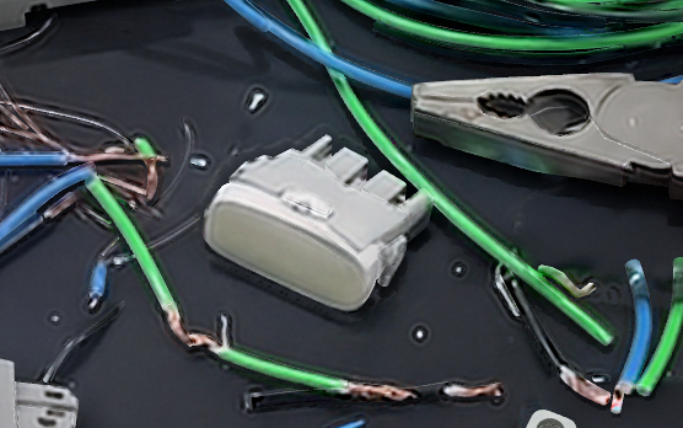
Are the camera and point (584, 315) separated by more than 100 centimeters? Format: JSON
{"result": false}
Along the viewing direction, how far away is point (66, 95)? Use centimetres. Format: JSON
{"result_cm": 66.6}
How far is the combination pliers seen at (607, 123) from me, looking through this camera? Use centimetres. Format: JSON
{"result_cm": 64.1}
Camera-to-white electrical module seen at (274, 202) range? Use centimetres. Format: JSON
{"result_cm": 62.6}
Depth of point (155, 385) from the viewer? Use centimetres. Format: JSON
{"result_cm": 61.9}
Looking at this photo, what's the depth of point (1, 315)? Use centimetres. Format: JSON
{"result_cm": 62.9}
